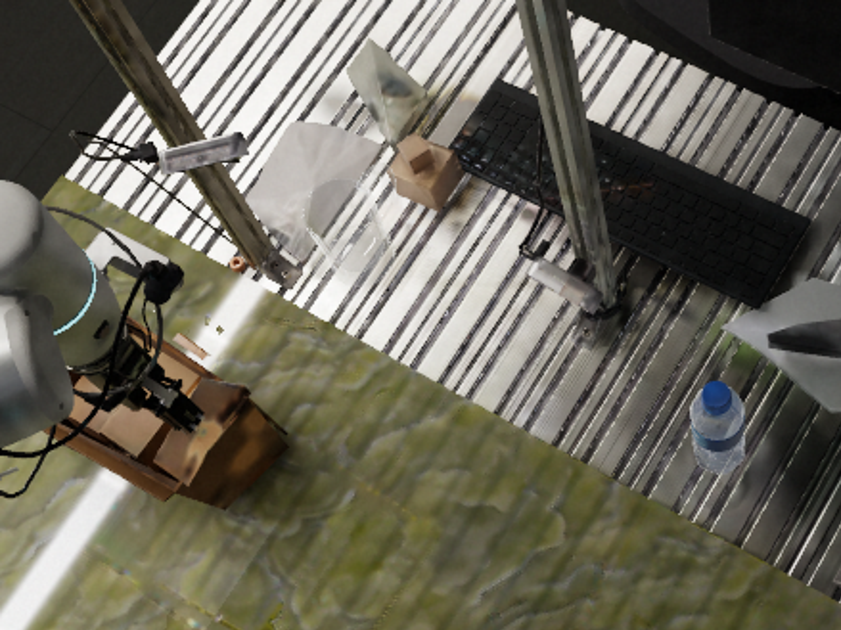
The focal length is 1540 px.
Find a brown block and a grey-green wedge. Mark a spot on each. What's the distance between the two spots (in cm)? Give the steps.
Brown block: pixel (420, 177), depth: about 187.3 cm
Grey-green wedge: pixel (386, 94), depth: about 194.8 cm
Gap across the image: about 12.6 cm
Depth gap = 194.8 - 187.3 = 7.5 cm
Total distance = sqrt(gap across the image^2 + depth gap^2) = sqrt(12.6^2 + 7.5^2) = 14.7 cm
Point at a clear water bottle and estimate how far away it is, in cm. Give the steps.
Position in the image: (723, 431)
Opposite edges: (692, 431), (742, 431)
Size in the image = 742 - 692 = 50 px
Real size: about 5.4 cm
Depth = focal length * real size / size in the image = 1540 * 5.4 / 50 = 166.3 cm
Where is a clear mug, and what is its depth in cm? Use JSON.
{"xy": [340, 215], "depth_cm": 186.5}
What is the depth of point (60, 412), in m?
1.273
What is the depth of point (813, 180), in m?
1.897
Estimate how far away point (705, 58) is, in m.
2.320
